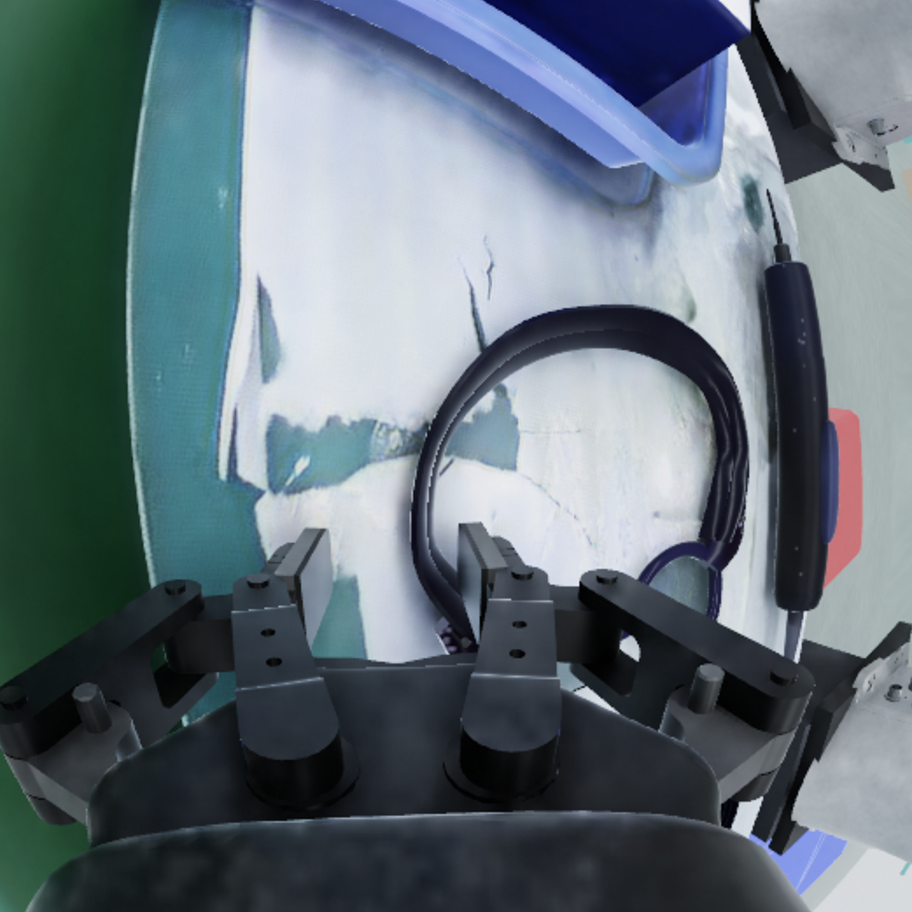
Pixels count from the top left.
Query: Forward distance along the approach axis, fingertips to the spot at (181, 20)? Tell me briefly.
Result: Something like 2.1 centimetres.
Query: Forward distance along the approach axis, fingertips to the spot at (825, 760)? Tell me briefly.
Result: Something like 5.1 centimetres.
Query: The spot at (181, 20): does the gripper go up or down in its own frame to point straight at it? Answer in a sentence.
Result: You'd move up.
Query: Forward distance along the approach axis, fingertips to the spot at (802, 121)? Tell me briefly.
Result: Something like 12.5 centimetres.
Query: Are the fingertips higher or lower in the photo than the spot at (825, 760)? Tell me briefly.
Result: The fingertips are higher in the photo.
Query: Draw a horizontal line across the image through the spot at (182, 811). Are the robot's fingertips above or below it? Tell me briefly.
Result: The robot's fingertips appear above the spot at (182, 811) in the image.
